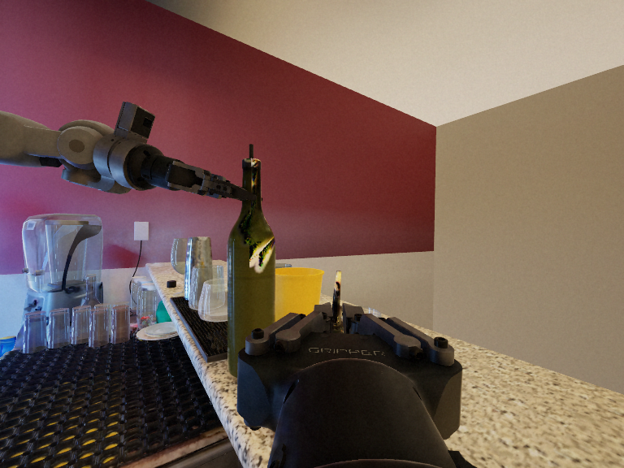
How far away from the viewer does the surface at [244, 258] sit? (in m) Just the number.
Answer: 0.358
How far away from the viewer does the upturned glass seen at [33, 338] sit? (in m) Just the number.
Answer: 0.981
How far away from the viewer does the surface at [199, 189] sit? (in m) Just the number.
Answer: 0.369
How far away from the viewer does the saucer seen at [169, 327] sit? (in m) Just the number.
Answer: 1.227
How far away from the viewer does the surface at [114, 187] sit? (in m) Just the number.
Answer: 0.416
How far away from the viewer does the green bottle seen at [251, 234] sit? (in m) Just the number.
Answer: 0.361
